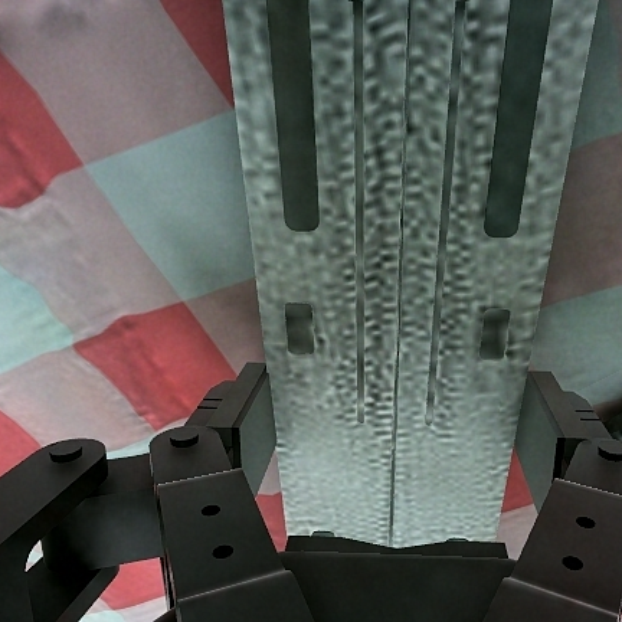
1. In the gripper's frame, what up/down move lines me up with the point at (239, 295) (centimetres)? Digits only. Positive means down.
-2
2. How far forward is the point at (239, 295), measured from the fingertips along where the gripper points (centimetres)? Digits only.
2
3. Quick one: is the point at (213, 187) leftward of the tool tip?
Yes
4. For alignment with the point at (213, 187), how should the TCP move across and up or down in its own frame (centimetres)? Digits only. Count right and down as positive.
[-5, -5]
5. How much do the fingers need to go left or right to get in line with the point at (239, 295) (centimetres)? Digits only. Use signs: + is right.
-4
